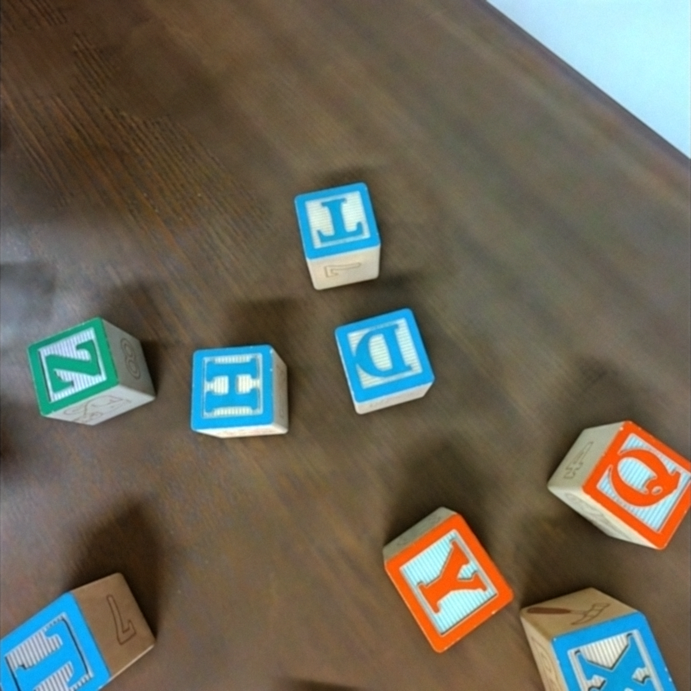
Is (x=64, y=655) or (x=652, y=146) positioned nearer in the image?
(x=64, y=655)

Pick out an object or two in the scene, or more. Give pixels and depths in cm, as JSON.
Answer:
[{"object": "letter block", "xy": [372, 374], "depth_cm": 15.8}]

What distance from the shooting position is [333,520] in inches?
6.83

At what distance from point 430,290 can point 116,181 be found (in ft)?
0.547

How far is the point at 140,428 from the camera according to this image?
0.188 metres

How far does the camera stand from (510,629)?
0.160 metres

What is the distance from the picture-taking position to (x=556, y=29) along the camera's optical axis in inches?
8.78

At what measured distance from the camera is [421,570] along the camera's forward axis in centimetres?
14.0

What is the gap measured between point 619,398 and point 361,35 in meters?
0.226

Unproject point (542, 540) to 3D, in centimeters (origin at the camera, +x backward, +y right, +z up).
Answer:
(-16.7, 7.5, -7.4)

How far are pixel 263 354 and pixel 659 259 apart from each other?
0.178m

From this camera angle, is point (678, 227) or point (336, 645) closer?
point (336, 645)

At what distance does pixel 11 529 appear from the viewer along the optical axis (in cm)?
17.9

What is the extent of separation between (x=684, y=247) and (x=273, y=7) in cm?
24.9

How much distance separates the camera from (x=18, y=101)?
0.242 meters

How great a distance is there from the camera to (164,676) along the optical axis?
162 mm

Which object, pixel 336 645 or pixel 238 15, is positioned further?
pixel 238 15

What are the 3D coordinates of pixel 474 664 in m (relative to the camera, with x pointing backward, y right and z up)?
(-0.157, 0.046, -0.114)
